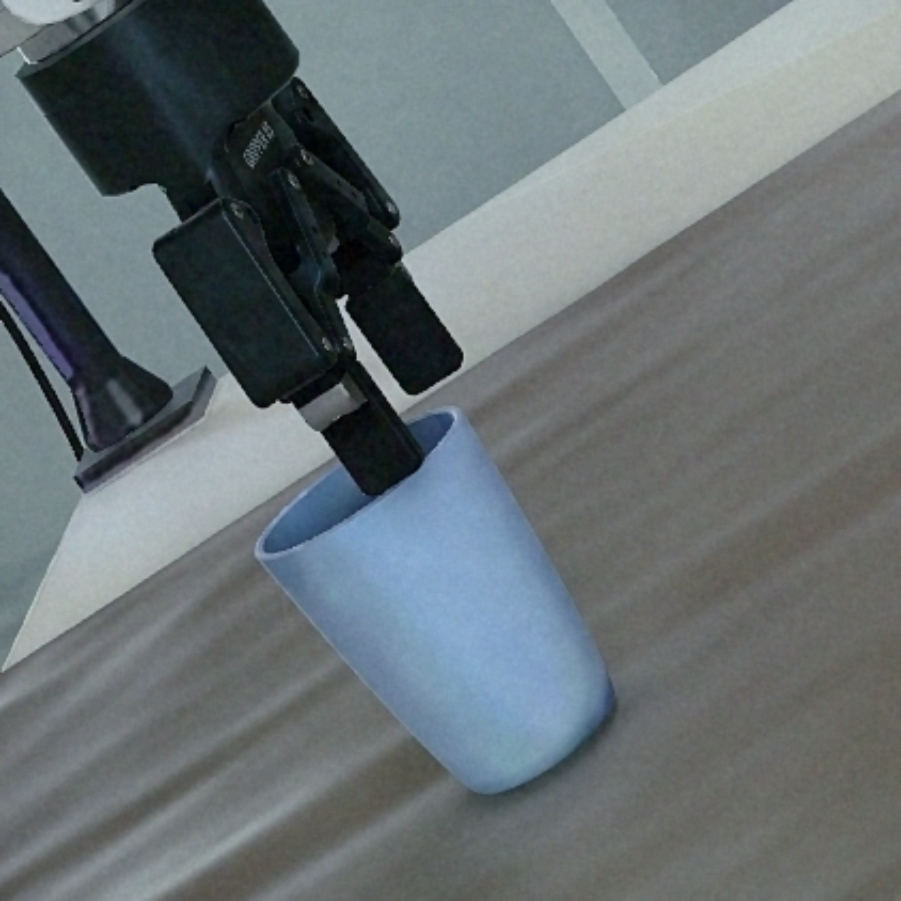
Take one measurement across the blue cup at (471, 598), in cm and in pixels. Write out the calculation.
True span ≈ 7.0 cm
Edges: (354, 670), (546, 553)
Span in pixels = √((546 − 354)² + (670 − 553)²) = 225 px
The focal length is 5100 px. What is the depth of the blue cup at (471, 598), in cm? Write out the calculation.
Distance = focal length × true span ÷ span in pixels = 5100 × 7.0 ÷ 225 = 158.7 cm
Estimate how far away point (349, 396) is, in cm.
151.2
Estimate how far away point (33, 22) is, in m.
1.491
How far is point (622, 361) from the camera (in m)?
2.001
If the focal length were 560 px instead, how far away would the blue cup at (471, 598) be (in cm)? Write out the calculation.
Distance = focal length × true span ÷ span in pixels = 560 × 7.0 ÷ 225 = 17.4 cm
